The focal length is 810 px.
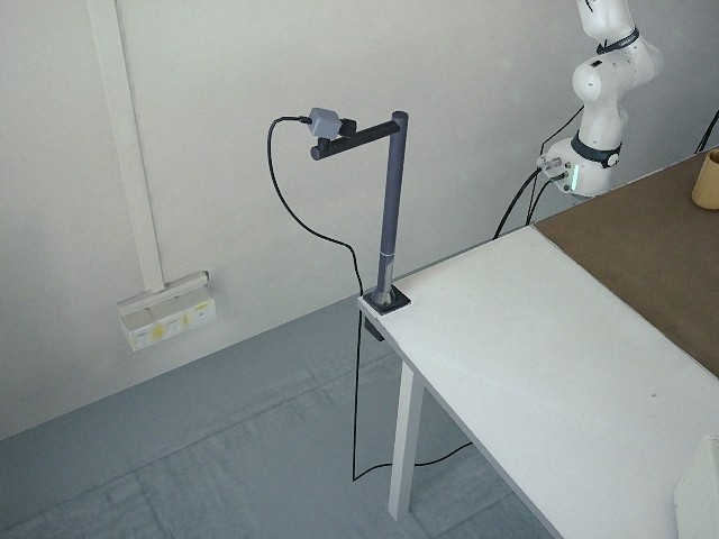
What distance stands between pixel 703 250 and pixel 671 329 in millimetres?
289

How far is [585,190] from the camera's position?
216.9cm

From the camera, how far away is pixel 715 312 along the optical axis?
1732 mm

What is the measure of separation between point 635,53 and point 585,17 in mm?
148

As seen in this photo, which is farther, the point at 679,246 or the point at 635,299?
the point at 679,246

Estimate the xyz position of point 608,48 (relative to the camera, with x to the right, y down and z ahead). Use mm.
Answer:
(614, -545, 1997)

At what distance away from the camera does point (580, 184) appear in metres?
2.16

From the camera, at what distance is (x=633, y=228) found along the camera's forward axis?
6.339ft

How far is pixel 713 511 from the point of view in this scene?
1.18 meters

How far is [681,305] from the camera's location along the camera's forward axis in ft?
5.72

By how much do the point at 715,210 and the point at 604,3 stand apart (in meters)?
0.57

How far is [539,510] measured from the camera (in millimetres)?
1378

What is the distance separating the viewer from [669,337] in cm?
168.1

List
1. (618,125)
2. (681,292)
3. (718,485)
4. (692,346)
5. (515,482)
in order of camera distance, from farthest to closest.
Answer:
(618,125) > (681,292) > (692,346) > (515,482) > (718,485)

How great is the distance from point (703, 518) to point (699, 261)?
2.602 ft

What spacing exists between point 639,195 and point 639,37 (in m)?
0.38

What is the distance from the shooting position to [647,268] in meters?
1.83

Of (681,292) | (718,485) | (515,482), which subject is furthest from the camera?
(681,292)

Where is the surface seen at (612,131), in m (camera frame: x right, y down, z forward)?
(0.643, -0.350, 2.055)

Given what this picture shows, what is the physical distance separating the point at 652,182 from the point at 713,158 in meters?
0.16

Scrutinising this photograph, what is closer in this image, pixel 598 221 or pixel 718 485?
pixel 718 485

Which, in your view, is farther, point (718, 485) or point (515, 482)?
point (515, 482)

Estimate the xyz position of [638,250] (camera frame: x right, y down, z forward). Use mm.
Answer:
(646, -43, 1873)
